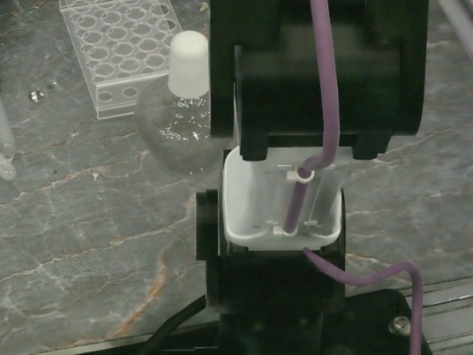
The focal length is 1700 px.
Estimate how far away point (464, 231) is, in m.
1.169
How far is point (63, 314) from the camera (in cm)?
111.1
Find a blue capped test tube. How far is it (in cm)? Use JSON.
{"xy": [8, 145], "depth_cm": 121.3}
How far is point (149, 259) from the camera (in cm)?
114.8
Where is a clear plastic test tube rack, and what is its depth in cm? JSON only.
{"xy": [124, 83], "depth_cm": 122.9}
